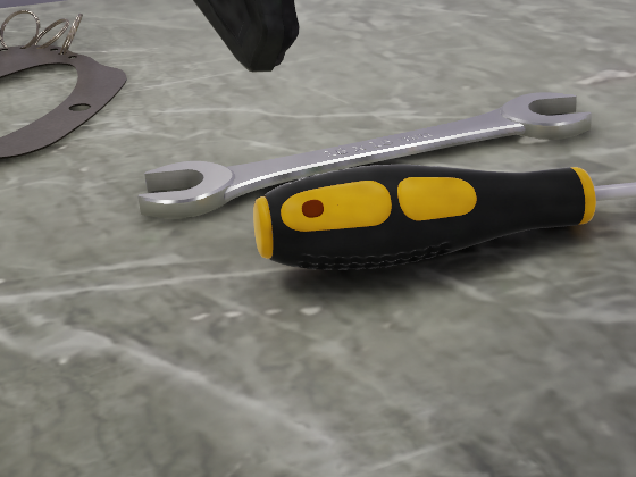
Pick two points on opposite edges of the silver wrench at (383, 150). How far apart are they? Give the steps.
True size ≈ 16.4 cm
Opposite edges: (138, 198), (579, 112)
Apparent size = √((579 - 138)² + (198 - 112)²) = 449 px
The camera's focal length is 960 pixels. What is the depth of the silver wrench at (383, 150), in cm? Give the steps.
Distance from the camera = focal length × true size / apparent size = 960 × 16.4 / 449 = 35.1 cm
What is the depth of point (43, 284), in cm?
27.9
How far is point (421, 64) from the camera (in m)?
0.454
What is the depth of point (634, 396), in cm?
22.5
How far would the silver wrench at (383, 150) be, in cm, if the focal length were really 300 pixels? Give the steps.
Distance from the camera = focal length × true size / apparent size = 300 × 16.4 / 449 = 11.0 cm
